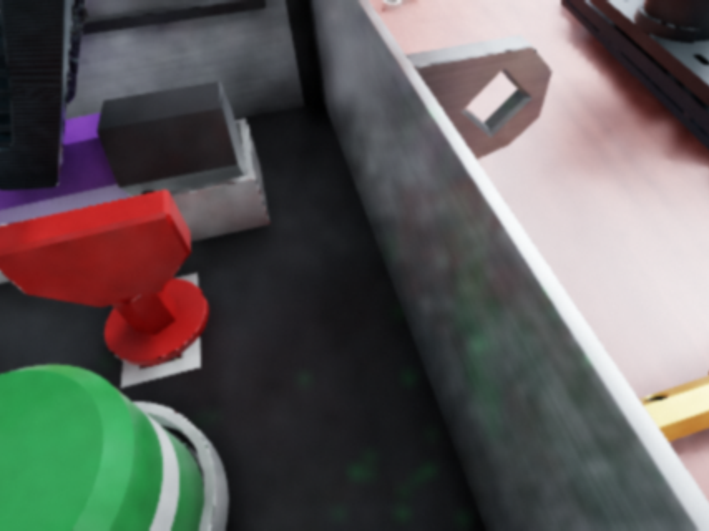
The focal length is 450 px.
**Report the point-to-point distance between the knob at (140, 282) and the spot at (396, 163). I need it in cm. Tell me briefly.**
My estimate is 7.4 centimetres.

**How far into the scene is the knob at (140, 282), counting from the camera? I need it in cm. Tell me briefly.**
I'd say 12.1 centimetres.

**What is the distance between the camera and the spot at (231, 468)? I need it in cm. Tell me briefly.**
11.3 centimetres, roughly.

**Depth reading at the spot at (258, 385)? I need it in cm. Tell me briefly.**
Depth: 12.6 centimetres.

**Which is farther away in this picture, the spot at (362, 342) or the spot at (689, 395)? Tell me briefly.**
The spot at (689, 395) is the farther one.

